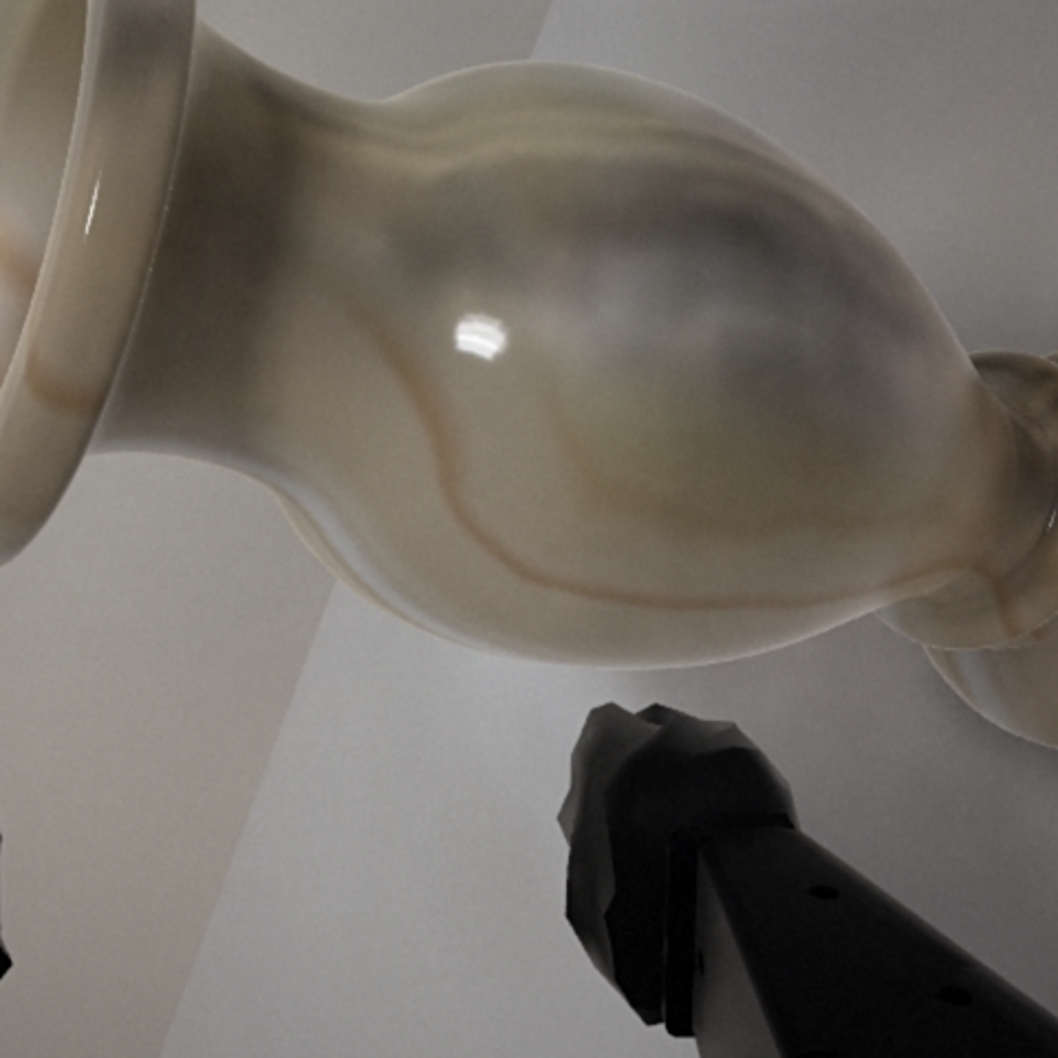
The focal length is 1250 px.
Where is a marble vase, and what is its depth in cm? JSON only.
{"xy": [499, 318], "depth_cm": 12.2}
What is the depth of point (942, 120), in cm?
27.6
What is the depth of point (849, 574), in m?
0.15
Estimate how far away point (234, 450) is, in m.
0.13
